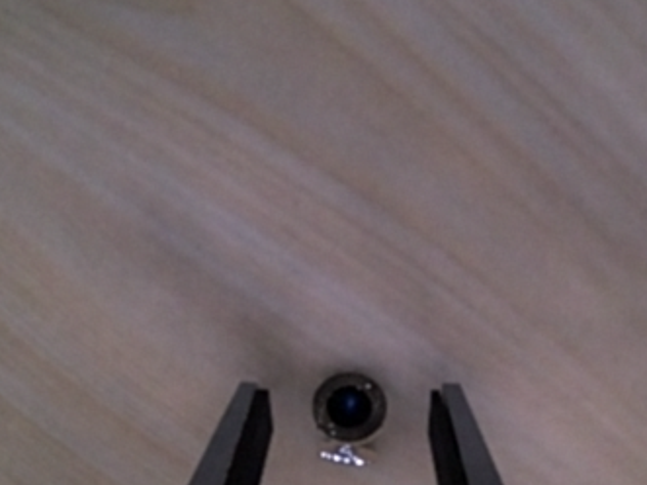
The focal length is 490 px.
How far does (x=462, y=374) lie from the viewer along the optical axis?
116mm

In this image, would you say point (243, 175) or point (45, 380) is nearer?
point (243, 175)

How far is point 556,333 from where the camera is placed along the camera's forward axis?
11.1 cm

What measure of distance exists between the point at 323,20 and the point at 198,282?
6.6 centimetres

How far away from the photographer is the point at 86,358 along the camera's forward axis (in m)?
0.123

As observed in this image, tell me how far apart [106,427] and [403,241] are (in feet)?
0.335

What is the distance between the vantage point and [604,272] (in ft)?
0.347

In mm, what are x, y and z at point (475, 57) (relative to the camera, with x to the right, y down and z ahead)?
(32, -40, 95)

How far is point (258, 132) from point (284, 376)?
0.196ft

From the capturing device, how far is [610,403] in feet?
0.379

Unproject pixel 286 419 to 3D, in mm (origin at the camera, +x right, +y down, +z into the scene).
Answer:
(-10, 46, 123)

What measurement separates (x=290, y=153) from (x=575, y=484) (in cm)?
12.8

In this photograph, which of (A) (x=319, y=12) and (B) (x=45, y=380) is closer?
(A) (x=319, y=12)

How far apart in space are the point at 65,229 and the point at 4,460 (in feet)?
0.326

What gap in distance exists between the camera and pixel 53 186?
0.362ft

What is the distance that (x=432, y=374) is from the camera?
11.6cm

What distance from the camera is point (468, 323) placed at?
0.112 meters

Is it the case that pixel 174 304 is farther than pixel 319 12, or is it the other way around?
pixel 174 304

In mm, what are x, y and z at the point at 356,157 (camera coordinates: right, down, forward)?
(7, -18, 103)

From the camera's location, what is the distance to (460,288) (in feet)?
0.360

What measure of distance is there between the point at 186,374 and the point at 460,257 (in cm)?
7.5
